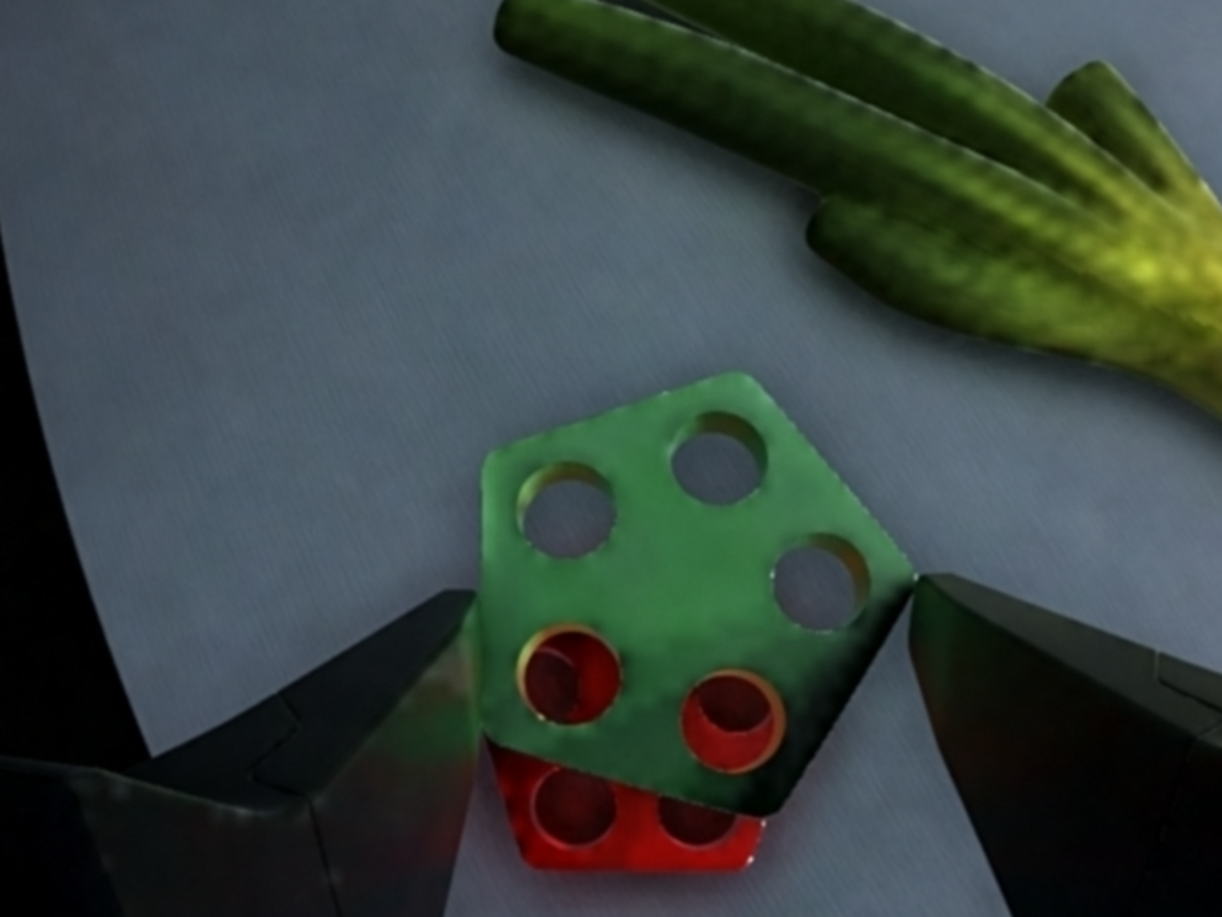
the green onion located at [997, 171] depth (from camera): 15 cm.
the green pentagon block located at [673, 550] est. width: 5 cm.
depth at the green pentagon block located at [673, 550]: 11 cm.
